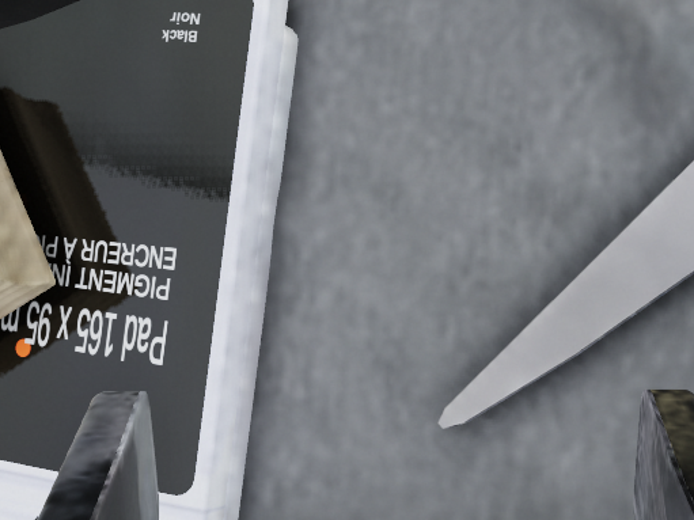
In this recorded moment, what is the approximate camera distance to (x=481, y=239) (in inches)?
9.28

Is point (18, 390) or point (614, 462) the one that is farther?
point (18, 390)

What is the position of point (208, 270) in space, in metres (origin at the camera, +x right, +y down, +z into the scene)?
(-0.027, 0.002, 0.240)

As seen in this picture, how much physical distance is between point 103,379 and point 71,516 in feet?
0.387

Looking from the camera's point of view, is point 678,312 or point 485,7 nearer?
point 678,312

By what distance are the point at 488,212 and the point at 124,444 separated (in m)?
0.110

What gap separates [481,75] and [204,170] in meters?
0.057

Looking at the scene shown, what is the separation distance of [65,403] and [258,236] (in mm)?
52

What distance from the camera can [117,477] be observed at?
0.463ft

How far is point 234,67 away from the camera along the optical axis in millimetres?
241

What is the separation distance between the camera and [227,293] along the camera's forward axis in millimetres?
238

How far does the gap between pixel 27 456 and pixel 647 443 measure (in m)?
0.144

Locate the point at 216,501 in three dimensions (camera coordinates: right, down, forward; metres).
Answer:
(-0.026, 0.048, 0.241)

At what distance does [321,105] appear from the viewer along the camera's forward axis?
0.250m

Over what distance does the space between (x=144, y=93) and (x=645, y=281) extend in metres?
0.106

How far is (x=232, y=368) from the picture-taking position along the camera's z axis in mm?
241

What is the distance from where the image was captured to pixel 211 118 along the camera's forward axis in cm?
24.2

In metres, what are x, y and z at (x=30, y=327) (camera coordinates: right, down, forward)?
(-0.066, 0.014, 0.255)

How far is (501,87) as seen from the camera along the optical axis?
9.30 inches

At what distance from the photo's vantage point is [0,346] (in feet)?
0.846

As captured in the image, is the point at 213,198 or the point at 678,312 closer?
the point at 678,312
